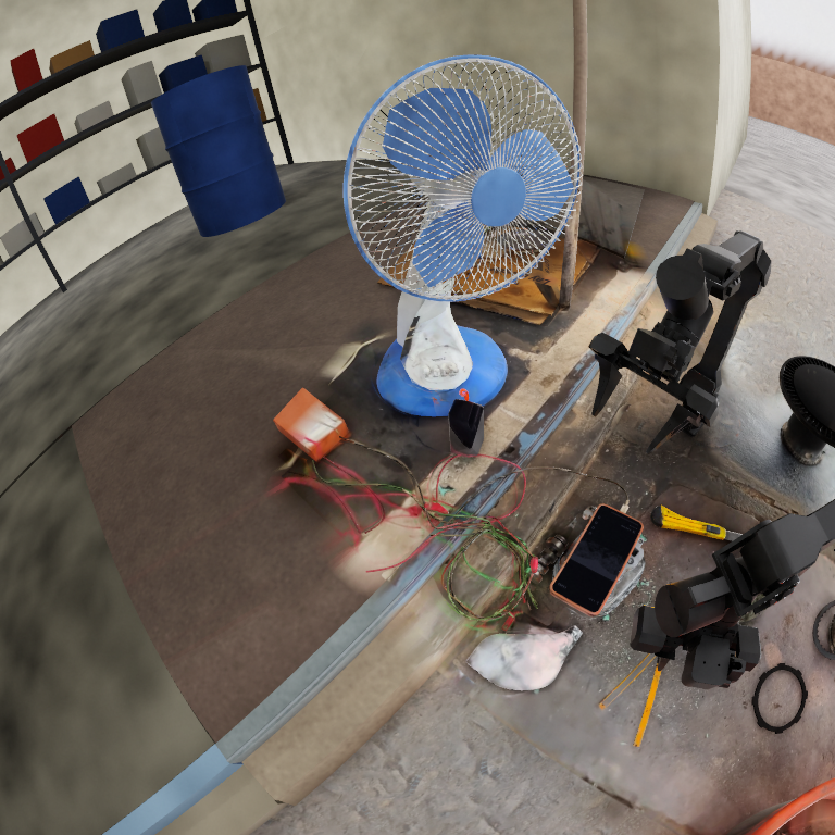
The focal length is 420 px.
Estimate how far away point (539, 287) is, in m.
1.043
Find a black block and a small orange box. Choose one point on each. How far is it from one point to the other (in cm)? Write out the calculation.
Black block: pixel (469, 444), depth: about 64.9 cm
Small orange box: pixel (325, 431), depth: about 77.1 cm
Offset across the image: about 25.2 cm
Depth offset = 77.1 - 64.9 = 12.2 cm
Total distance = sqrt(offset across the image^2 + depth offset^2) = sqrt(25.2^2 + 12.2^2) = 28.0 cm
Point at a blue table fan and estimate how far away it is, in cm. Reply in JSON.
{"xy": [448, 170], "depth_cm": 53.7}
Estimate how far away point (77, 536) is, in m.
0.726
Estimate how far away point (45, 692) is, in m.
0.464
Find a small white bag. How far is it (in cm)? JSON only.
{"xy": [506, 662], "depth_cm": 53.8}
